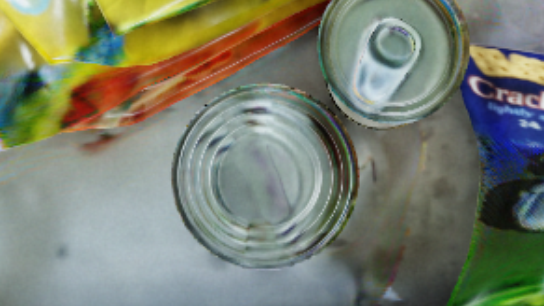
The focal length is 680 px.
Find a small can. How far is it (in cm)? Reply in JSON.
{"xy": [390, 47], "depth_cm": 24.9}
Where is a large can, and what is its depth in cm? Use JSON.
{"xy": [272, 194], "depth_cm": 26.6}
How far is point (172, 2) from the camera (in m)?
0.225
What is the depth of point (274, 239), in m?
0.268
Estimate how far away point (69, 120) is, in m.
0.281
